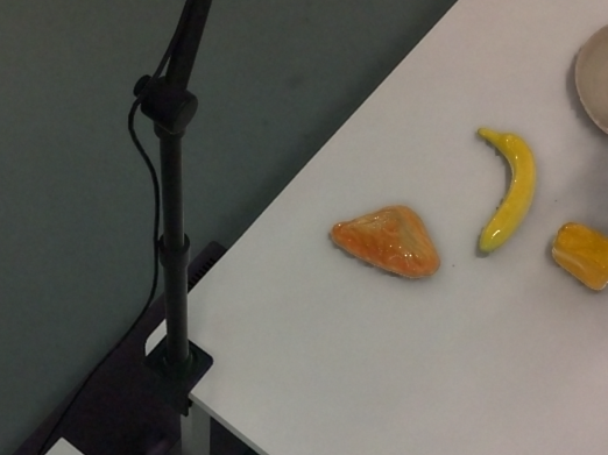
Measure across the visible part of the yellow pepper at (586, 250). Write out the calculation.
Actual size ~ 6.6 cm
Endpoints: (570, 273), (599, 232)
Size in the image = sqrt((599 - 570)**2 + (273 - 232)**2) = 50 px
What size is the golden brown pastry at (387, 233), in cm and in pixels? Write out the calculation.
Actual size ~ 12.5 cm
Endpoints: (356, 218), (440, 260)
Size in the image = sqrt((440 - 356)**2 + (260 - 218)**2) = 94 px
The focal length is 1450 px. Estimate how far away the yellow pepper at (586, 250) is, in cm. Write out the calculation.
Depth = focal length * actual size / size in the image = 1450 * 6.6 / 50 = 191.4 cm
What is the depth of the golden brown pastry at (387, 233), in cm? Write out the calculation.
Depth = focal length * actual size / size in the image = 1450 * 12.5 / 94 = 192.8 cm
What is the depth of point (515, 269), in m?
1.957
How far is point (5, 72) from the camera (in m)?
3.065
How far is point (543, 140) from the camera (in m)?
2.040
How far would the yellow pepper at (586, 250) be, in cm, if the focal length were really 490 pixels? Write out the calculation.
Depth = focal length * actual size / size in the image = 490 * 6.6 / 50 = 64.7 cm
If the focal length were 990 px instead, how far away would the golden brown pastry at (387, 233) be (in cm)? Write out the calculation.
Depth = focal length * actual size / size in the image = 990 * 12.5 / 94 = 131.6 cm
